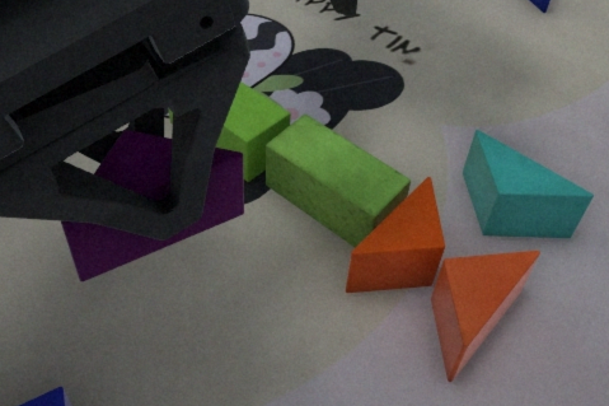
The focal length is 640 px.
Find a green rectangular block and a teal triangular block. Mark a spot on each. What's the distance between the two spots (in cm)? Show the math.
Green rectangular block: at (299, 158), depth ≈ 27.7 cm
Teal triangular block: at (509, 203), depth ≈ 26.5 cm
Gap across the image ≈ 8.8 cm
Depth gap = 27.7 - 26.5 = 1.2 cm
Distance = √(gap across the image² + depth gap²) = √(8.8² + 1.2²) = 8.9 cm
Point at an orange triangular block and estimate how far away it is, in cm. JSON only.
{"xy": [413, 236], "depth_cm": 24.7}
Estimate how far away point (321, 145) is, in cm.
28.3
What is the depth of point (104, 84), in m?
0.122
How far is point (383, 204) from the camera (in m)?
0.258
